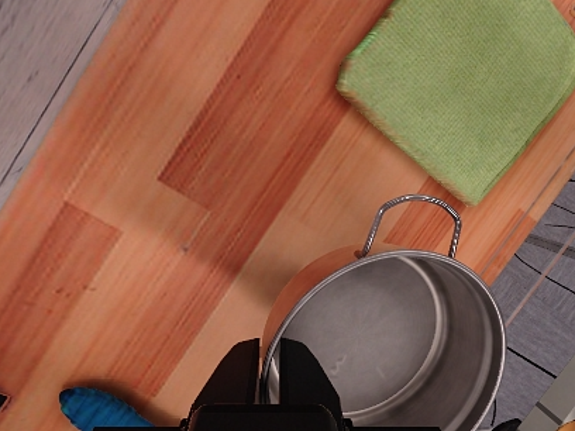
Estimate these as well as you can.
Query: What is the depth value of the green cloth located at (467, 88)?
Result: 0.183m
Query: What is the depth value of pixel (351, 38)?
Result: 0.173m
Query: What is the depth value of pixel (281, 275)?
Result: 0.194m
Query: What is the depth value of pixel (117, 428)?
Result: 0.101m
Query: What is the depth value of pixel (465, 69)?
Result: 0.181m
Query: What is the depth value of pixel (392, 31)?
Result: 0.169m
Query: Need depth of pixel (407, 159) from the camera.
Result: 0.193m
Query: camera to pixel (161, 64) distance pls
Result: 0.159m
